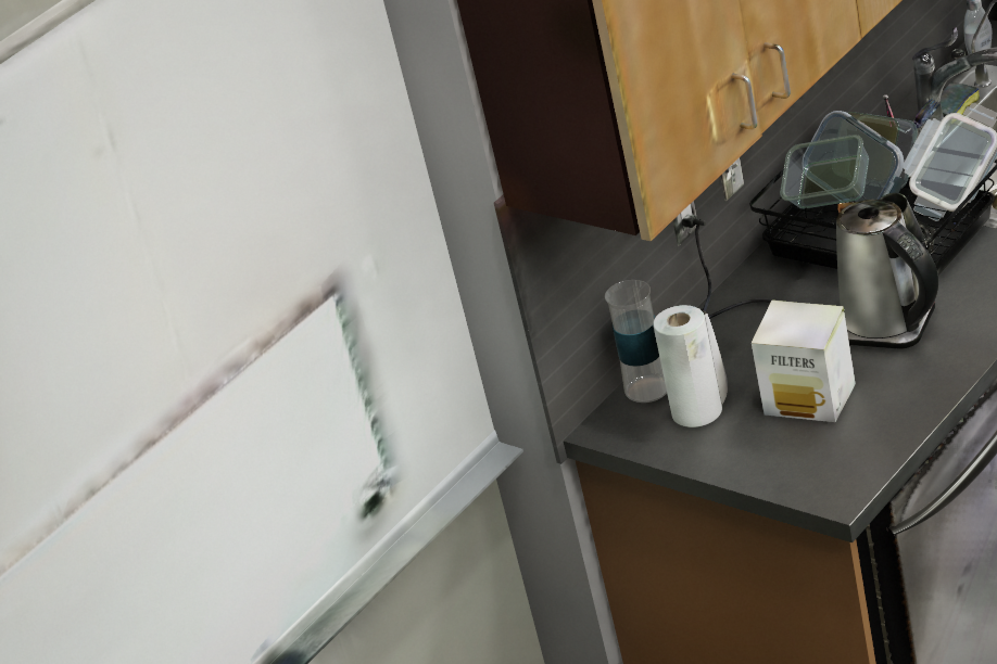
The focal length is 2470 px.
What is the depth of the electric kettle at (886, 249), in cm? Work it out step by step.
True size: about 25.2 cm
Edges: (884, 199), (890, 337)
Apparent size = sqrt((890 - 884)^2 + (337 - 199)^2) = 138 px
Depth = focal length * true size / apparent size = 2470 * 25.2 / 138 = 451.0 cm
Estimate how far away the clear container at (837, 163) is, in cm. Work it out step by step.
True size: about 16.9 cm
Edges: (781, 179), (867, 165)
Apparent size = sqrt((867 - 781)^2 + (179 - 165)^2) = 87 px
Depth = focal length * true size / apparent size = 2470 * 16.9 / 87 = 479.8 cm
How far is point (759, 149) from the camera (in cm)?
479.9
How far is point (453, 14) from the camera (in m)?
3.983
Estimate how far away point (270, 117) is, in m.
3.897
